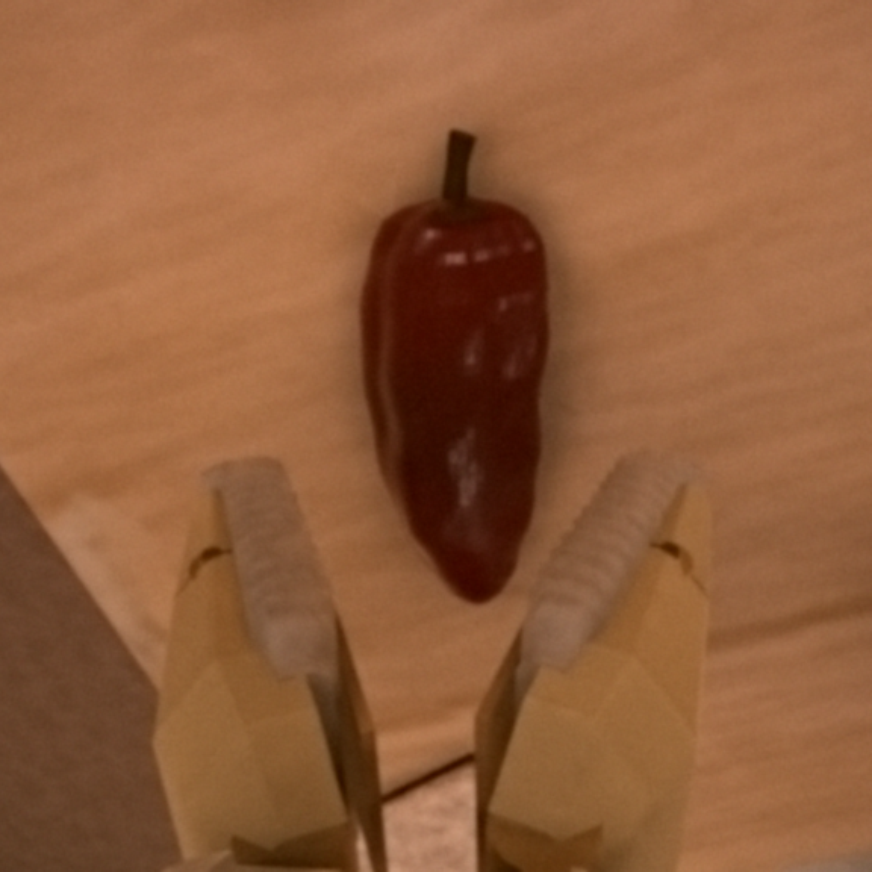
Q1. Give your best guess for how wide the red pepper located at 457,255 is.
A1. 0.052 m

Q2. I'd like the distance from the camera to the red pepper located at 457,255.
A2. Roughly 0.192 m.

